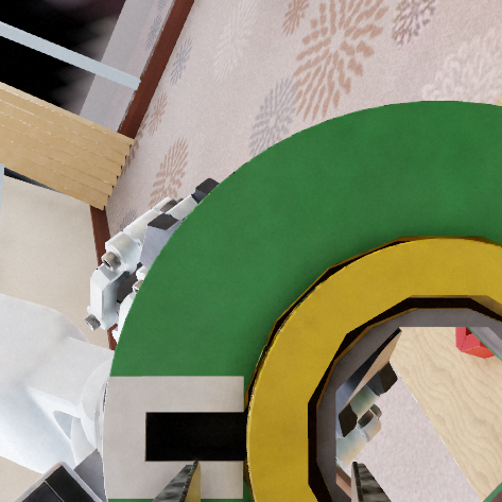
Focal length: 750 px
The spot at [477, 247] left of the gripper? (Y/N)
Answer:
N
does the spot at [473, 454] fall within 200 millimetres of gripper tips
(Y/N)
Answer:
N
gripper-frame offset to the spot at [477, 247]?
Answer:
36 millimetres right, 31 millimetres up, 25 millimetres forward
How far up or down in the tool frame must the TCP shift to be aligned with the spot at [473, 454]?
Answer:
229 millimetres down
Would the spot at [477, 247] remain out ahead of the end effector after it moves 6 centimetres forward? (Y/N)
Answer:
N
